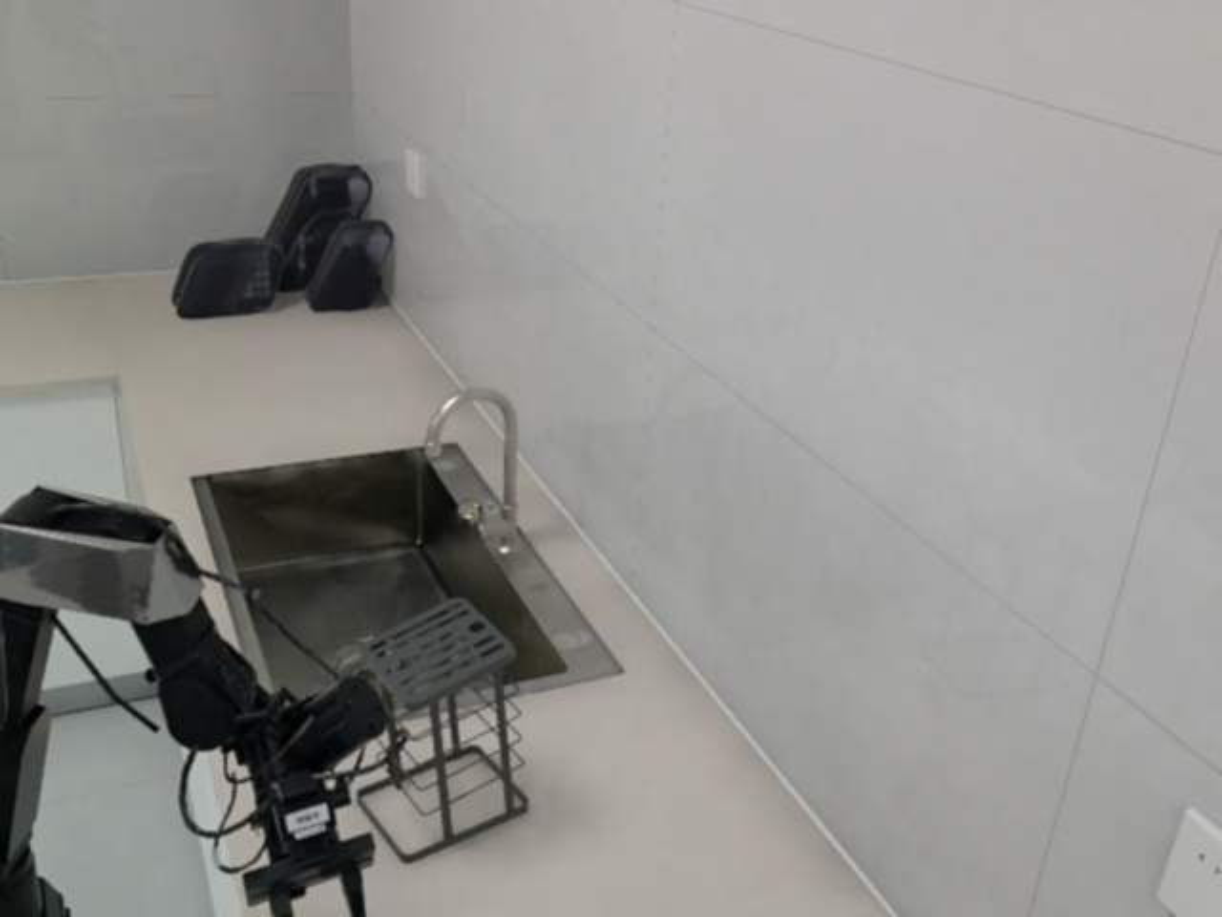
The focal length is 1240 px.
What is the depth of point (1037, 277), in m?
0.954
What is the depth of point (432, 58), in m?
2.303
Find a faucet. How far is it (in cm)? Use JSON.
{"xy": [503, 526], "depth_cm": 182.8}
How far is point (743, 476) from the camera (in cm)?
142.2
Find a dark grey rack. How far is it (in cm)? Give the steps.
Position in the image: (476, 671)
Edge pixels: (426, 611), (446, 847)
Size in pixels = sqrt((446 - 426)**2 + (847 - 611)**2) = 237 px
Physical size ~ 24.6 cm
Distance = focal length * physical size / size in pixels = 1240 * 24.6 / 237 = 128.7 cm
